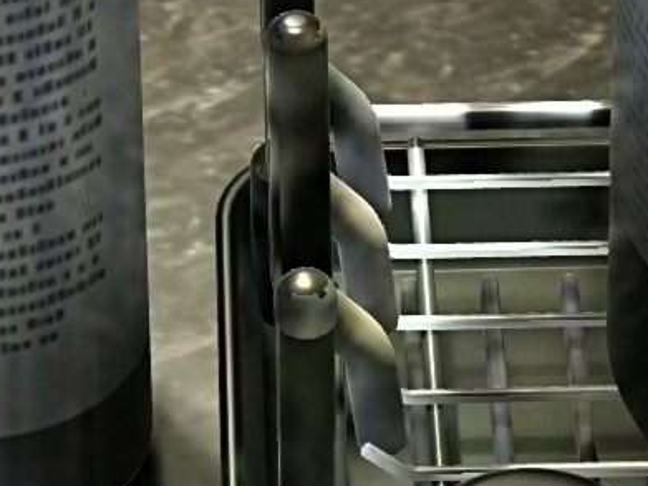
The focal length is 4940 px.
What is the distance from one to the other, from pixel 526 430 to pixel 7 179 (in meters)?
0.143

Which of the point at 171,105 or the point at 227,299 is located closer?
the point at 227,299

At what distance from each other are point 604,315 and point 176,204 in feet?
0.529

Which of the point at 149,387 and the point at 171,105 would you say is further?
the point at 171,105

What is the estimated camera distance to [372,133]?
1.047 metres

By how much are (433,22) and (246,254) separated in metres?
0.141

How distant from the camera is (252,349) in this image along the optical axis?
3.549 feet

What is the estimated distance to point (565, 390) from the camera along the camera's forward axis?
1015mm

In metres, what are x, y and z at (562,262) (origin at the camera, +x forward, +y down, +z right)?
(1.125, 0.005, 0.054)

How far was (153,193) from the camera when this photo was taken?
1.167 m

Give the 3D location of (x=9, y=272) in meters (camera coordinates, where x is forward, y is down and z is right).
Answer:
(1.024, 0.006, -0.065)

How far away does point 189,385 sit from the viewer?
111.3cm

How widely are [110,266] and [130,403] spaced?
4.3 centimetres

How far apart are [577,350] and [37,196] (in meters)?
0.144

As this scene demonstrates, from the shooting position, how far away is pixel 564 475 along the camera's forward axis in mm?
910

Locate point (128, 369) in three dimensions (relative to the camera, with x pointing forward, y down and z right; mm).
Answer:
(1065, 27, -42)

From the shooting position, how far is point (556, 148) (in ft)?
3.646

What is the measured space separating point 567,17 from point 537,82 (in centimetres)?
2.8

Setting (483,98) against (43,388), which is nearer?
(43,388)

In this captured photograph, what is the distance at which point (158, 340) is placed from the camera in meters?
1.125

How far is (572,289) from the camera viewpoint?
1.111 meters
